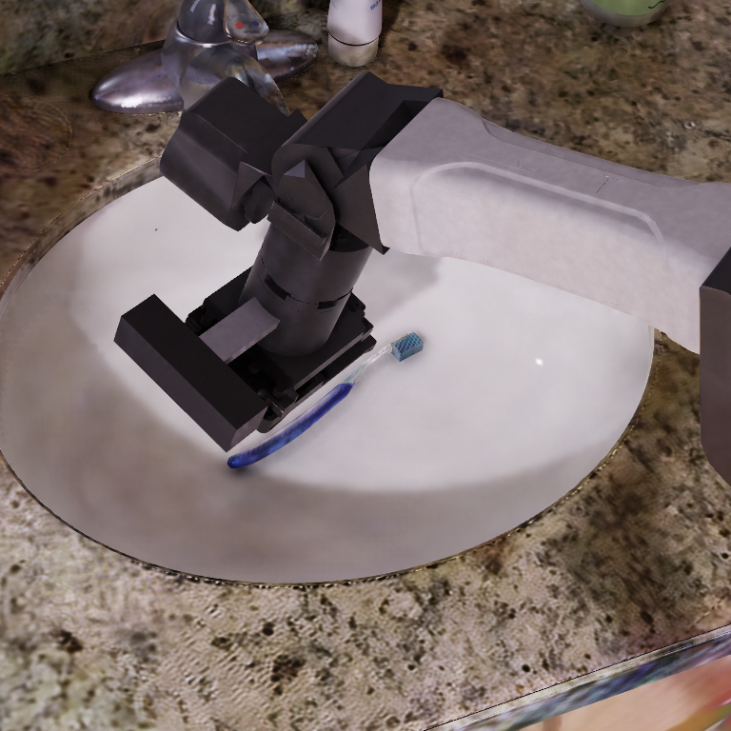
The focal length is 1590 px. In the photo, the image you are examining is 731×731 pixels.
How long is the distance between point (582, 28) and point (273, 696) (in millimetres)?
575

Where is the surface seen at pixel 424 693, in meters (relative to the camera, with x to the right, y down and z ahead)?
(0.031, 0.173, 0.837)

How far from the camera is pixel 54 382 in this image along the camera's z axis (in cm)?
108.0

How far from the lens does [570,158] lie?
2.406ft

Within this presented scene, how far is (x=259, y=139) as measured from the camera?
83.4 centimetres

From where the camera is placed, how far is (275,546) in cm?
101.4

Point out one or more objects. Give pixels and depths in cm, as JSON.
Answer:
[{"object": "dark blue toothbrush", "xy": [402, 347], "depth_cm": 114.7}]

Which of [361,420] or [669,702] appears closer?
[669,702]

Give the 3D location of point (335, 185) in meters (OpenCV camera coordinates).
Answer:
(-0.015, -0.088, 0.776)

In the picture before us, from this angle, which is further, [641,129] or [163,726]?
[641,129]

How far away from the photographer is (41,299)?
1.083 metres

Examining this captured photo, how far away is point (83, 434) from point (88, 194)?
161 mm

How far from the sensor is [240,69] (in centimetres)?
99.5

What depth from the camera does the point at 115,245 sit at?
1139mm

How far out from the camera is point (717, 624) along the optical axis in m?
0.874

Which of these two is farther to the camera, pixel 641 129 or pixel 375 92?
pixel 641 129

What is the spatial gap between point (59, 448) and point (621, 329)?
38.4cm

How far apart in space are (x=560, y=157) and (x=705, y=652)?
1.025 ft
